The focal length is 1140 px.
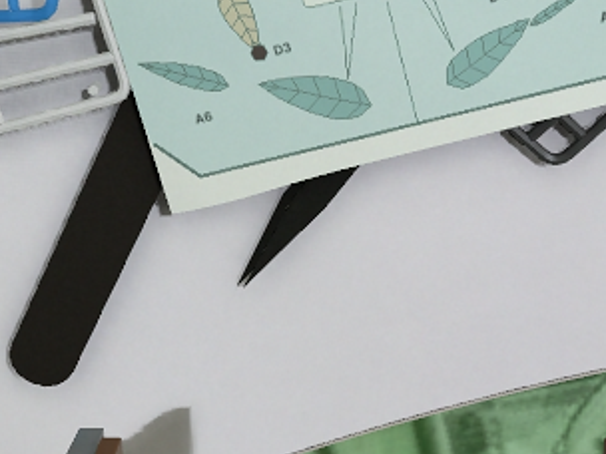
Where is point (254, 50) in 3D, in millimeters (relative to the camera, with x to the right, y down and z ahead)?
(-12, -45, 289)

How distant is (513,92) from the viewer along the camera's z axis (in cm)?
29.1

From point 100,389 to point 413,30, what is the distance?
0.138m

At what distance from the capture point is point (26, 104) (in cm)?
30.3

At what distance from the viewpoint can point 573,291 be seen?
317 millimetres

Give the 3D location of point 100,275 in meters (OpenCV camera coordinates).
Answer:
(-0.056, 0.013, 0.316)

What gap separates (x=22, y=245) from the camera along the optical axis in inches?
12.51

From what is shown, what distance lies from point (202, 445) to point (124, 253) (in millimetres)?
65

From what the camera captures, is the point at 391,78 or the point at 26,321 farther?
the point at 26,321

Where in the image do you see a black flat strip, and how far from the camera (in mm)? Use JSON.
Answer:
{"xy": [66, 323], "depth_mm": 322}

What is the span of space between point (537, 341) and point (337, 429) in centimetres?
6.4

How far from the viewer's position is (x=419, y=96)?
0.958 feet

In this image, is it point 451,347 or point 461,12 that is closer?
point 461,12

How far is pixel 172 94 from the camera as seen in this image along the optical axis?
0.294 meters

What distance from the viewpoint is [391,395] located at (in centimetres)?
33.1

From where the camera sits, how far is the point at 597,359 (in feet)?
1.065

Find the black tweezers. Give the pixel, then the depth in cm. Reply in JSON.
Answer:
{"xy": [302, 206], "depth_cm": 30.7}
